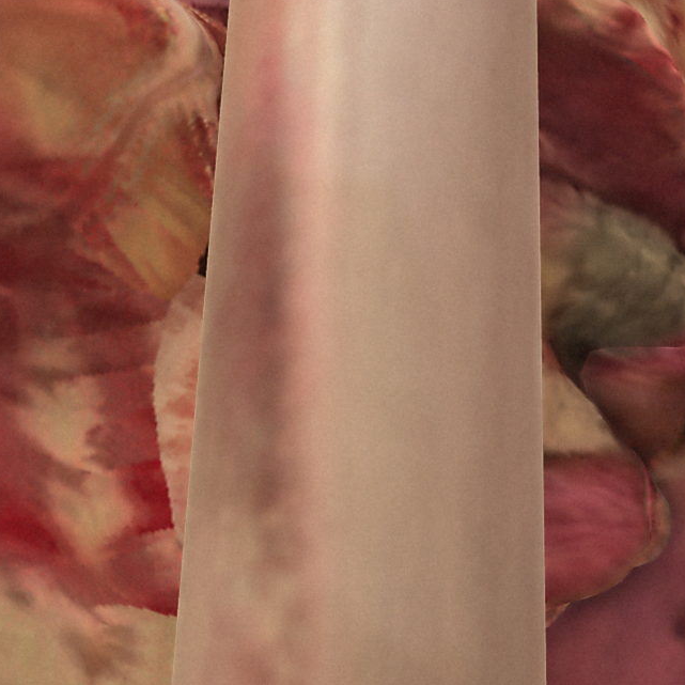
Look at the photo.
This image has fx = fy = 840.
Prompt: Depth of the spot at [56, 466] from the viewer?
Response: Maybe 0.165 m.

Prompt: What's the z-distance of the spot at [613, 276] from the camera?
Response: I'd estimate 0.183 m.

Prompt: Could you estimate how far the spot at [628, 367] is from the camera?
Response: 0.192 m or so.

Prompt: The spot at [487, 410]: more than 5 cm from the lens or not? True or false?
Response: true

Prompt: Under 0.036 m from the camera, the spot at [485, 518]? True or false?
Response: false

